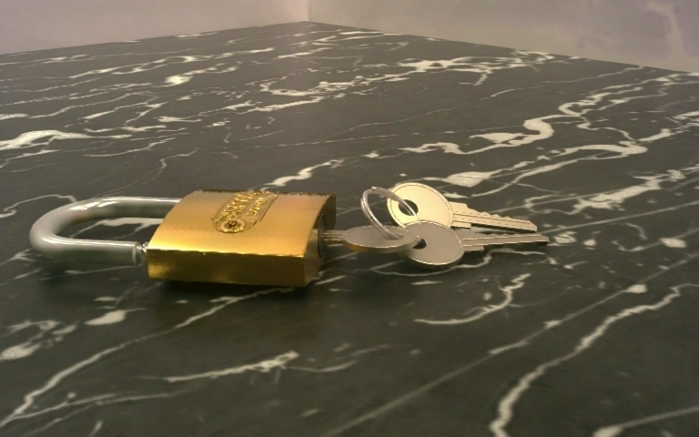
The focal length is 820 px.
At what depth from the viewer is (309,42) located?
61.8cm

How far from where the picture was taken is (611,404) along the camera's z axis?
155mm

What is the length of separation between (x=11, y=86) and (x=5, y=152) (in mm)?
154

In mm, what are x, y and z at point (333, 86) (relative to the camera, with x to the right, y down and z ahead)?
(-9, -73, 453)

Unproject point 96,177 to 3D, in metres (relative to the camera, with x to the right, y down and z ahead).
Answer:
(-0.092, -0.015, 0.299)

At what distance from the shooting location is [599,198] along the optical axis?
26.8 centimetres

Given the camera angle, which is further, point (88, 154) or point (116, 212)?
point (88, 154)

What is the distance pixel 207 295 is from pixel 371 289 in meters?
0.04

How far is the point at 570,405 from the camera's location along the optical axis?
0.15m

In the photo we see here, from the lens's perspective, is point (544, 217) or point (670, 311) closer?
point (670, 311)

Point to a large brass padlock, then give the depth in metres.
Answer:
(227, 242), 0.201 metres

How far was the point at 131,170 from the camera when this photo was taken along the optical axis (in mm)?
306

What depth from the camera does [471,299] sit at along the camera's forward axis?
0.20m

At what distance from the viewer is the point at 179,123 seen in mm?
377

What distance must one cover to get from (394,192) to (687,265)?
81 mm

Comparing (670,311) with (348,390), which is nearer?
(348,390)

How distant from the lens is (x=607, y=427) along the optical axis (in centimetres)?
14.9

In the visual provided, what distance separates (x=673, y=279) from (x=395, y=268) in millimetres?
71
